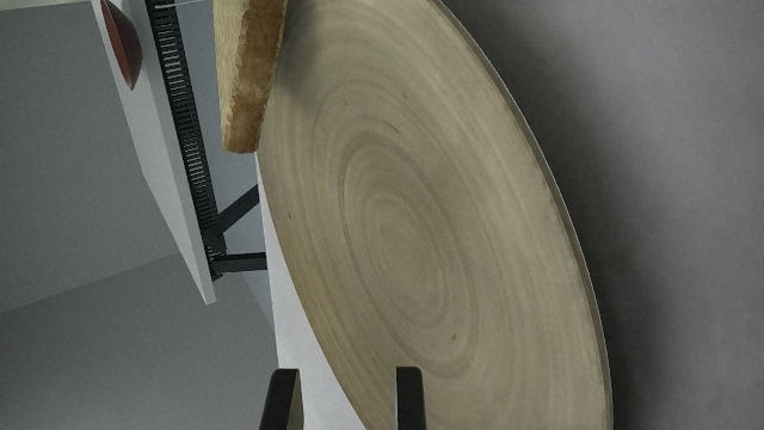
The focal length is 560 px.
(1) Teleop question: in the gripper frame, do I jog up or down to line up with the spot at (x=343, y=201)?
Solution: down
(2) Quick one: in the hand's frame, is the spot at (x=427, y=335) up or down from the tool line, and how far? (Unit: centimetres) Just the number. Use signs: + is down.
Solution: 9.1
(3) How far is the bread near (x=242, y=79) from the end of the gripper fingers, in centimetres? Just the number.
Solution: 17.6
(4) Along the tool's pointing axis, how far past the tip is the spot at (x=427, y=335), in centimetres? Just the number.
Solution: 12.3
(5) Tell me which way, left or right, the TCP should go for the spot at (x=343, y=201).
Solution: left
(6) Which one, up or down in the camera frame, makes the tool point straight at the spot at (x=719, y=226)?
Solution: up
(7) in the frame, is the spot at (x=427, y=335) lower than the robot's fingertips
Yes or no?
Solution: No.
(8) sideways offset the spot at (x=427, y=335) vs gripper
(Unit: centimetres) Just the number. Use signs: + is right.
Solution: 3.3
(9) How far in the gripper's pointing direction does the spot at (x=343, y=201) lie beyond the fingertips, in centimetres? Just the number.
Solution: 19.5
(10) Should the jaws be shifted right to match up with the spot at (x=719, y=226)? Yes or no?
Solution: Yes.
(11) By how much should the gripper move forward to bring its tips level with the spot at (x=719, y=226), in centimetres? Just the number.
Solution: 2.0
